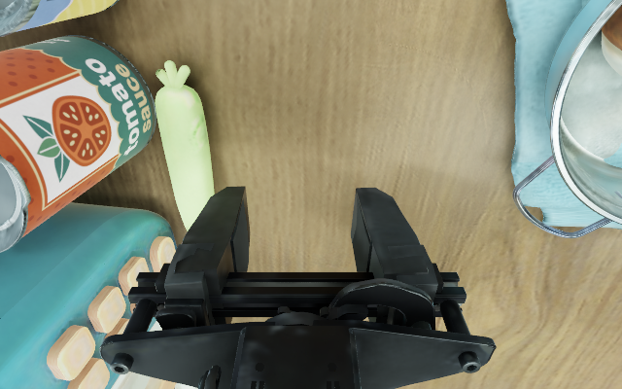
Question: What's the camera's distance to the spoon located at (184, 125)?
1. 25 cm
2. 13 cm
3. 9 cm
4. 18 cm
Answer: 4

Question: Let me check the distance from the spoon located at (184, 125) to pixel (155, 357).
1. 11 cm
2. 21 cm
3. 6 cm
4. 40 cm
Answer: 1

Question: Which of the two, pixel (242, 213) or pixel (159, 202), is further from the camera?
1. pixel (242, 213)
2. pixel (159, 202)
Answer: 2

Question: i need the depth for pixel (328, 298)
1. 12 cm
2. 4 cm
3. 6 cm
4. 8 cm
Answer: 1

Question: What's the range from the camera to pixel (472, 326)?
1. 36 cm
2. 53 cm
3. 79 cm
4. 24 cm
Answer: 4

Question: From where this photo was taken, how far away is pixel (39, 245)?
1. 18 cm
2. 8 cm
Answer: 1

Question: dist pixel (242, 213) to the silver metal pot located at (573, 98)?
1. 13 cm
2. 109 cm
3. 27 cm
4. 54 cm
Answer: 1

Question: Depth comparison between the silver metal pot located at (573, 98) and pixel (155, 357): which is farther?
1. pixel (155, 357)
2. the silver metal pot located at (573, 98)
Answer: 2

